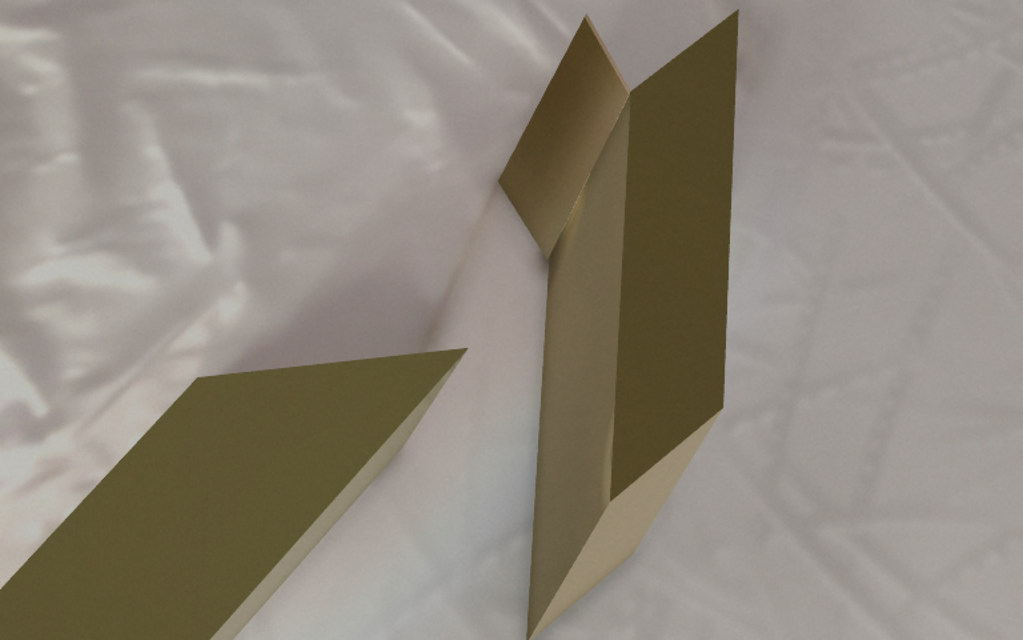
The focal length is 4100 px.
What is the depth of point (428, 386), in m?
2.332
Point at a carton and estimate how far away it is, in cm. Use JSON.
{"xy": [260, 479], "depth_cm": 227.9}
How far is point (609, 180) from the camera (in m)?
2.404
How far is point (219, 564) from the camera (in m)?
2.251
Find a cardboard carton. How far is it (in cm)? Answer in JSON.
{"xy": [570, 179], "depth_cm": 248.7}
